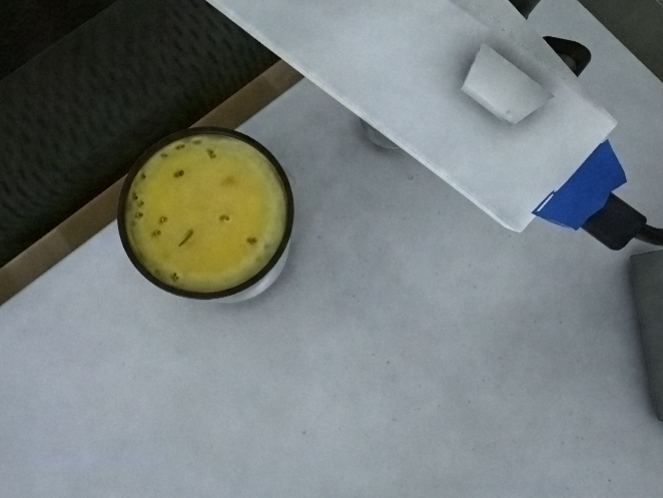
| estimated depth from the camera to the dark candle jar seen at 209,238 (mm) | 257 |
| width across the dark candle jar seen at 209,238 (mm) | 88 |
